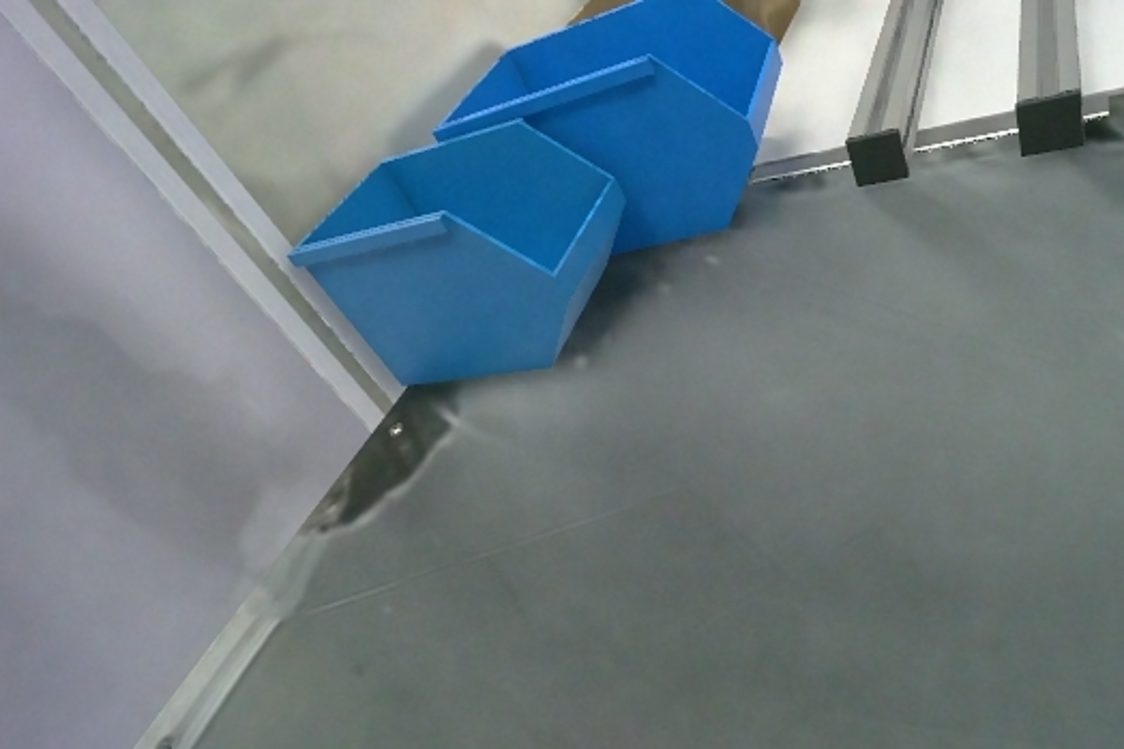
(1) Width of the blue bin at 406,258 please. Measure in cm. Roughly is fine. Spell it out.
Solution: seventeen centimetres
